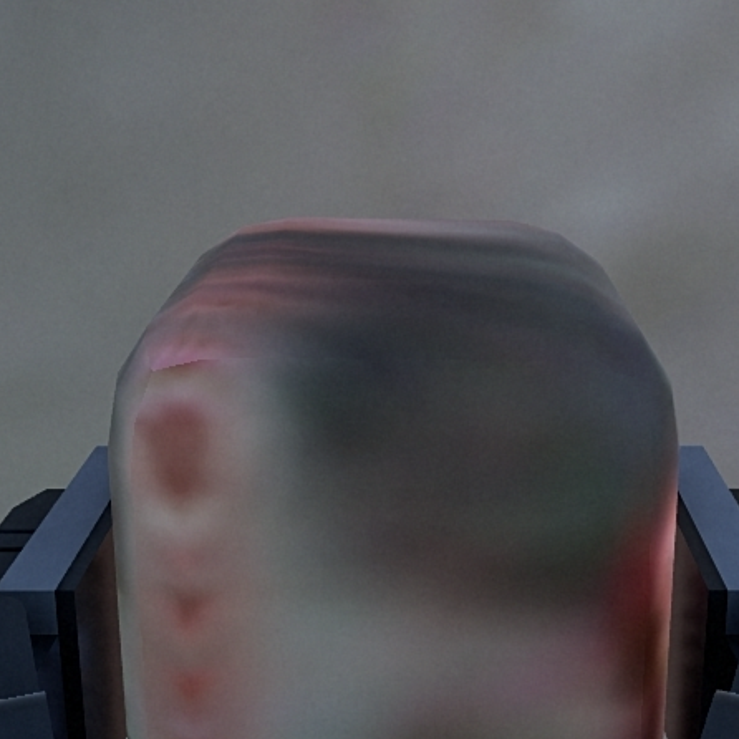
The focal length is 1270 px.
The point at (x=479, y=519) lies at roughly 0.103 m from the camera.
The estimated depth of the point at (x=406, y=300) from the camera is 0.108 m.
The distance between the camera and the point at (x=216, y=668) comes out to 0.108 m.
